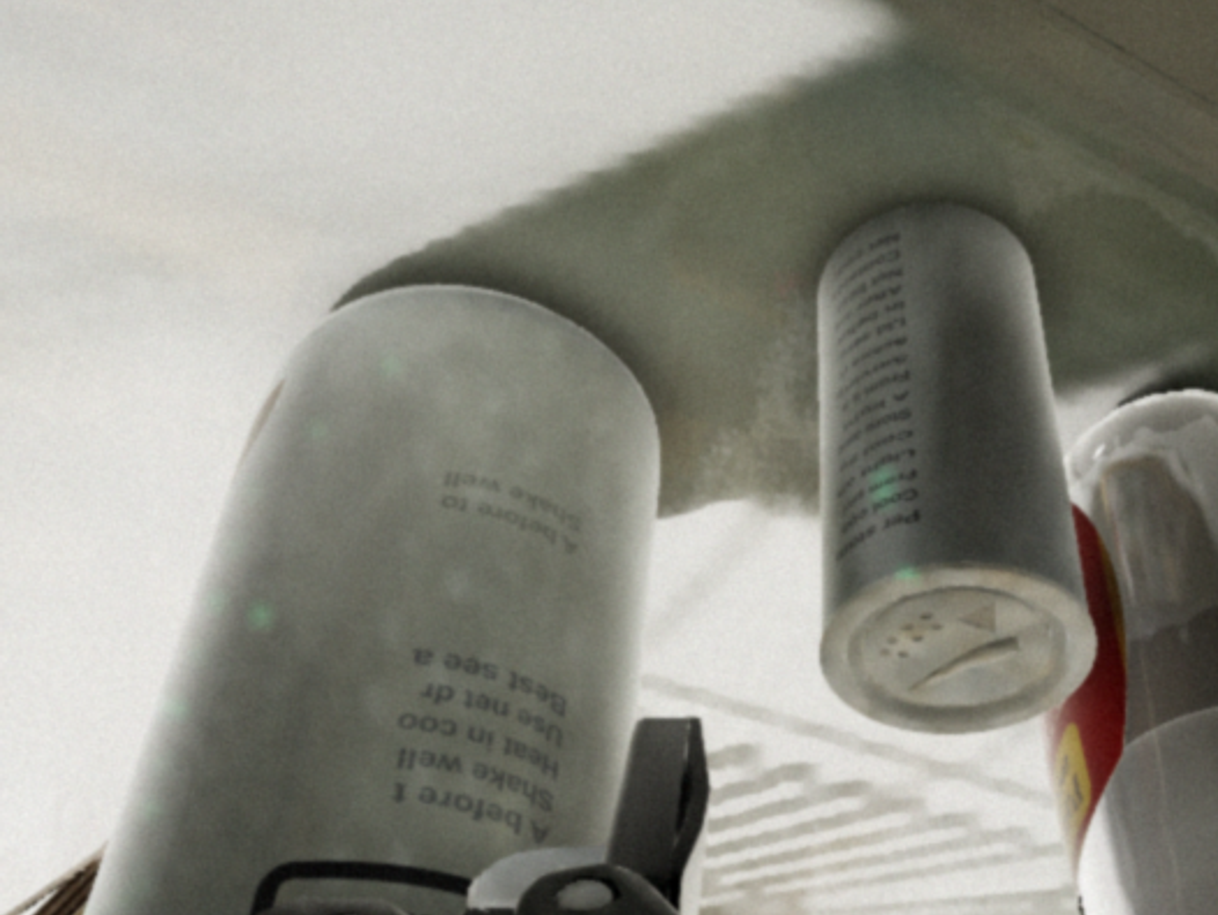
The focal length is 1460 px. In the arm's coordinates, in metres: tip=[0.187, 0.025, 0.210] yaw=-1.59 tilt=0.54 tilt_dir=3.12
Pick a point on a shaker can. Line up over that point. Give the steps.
Shaker can: at (922, 320)
Where the gripper would land: (920, 129)
Gap right in the image: about -0.001 m
Gap up in the image: about -0.013 m
Image right, in the arm's axes = (cos(yaw), sin(yaw)) = (cos(-1.59), sin(-1.59)) = (-0.019, -1.000)
Image up, in the arm's axes = (-sin(yaw), cos(yaw)) = (1.000, -0.019)
Move = gap right * image right + gap up * image up = -0.001 * (-0.019, -1.000) + (-0.013) * (1.000, -0.019) = (-0.013, 0.001) m
Target = tip + move = (0.187, 0.025) + (-0.013, 0.001) = (0.174, 0.026) m
Distance to move = sqrt((-0.013)^2 + 0.001^2) = 0.013 m
Lined up already (within 0.02 m)? 0.013 < 0.02, so yes
